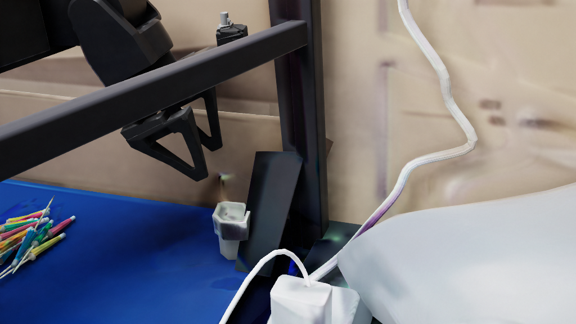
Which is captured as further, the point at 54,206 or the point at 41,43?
the point at 54,206

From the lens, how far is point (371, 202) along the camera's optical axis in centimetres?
63.6

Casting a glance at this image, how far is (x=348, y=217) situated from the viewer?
0.656 m

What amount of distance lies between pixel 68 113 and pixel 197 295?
0.295 metres

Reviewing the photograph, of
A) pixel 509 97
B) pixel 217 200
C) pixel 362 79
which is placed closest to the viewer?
pixel 509 97

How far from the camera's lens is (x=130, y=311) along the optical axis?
54.0 cm

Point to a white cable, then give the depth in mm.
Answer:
[468, 126], 530 mm

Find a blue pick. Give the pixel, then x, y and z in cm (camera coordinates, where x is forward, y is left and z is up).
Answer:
(27, 239), at (62.1, 29.2, -8.7)

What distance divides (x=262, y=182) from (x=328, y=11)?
190mm

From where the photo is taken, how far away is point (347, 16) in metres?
0.548

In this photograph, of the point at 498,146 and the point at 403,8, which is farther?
the point at 498,146

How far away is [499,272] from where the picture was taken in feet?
1.497

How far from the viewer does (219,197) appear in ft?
2.270

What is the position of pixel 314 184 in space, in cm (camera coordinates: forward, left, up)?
(60.2, -2.9, -2.4)

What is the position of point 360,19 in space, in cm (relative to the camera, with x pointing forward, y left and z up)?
(54.5, -7.1, 14.0)

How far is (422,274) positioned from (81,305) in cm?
33.3

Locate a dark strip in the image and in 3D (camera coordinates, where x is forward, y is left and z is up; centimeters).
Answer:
(272,185), at (59.2, 1.7, -2.5)

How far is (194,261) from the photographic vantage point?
0.606 metres

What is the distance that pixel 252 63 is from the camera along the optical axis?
457 mm

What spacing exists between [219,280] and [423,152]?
0.253m
